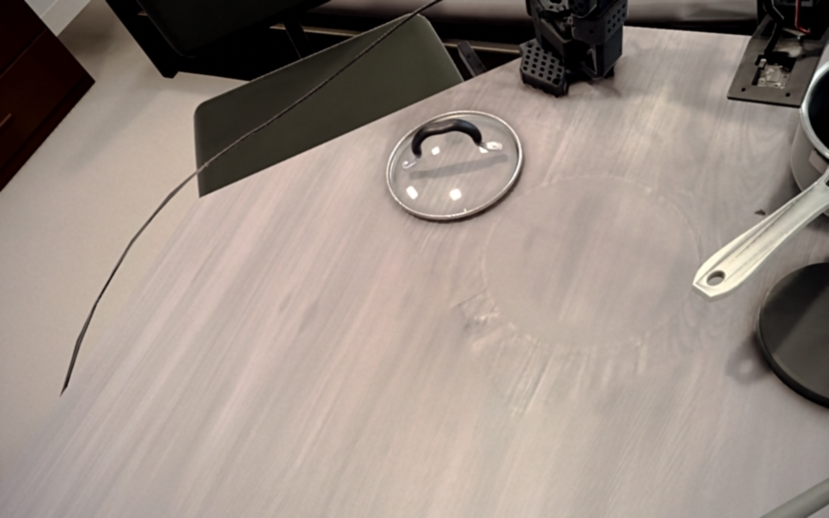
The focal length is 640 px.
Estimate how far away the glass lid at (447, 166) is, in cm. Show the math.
True span ≈ 14.5 cm
Edges: (388, 187), (519, 143)
Apparent span = sqrt((519 - 388)^2 + (187 - 143)^2) = 138 px
Depth = focal length * true span / apparent span = 640 * 14.5 / 138 = 67.2 cm
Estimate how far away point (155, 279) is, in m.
0.709
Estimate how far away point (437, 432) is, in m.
0.529
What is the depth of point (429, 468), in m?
0.514
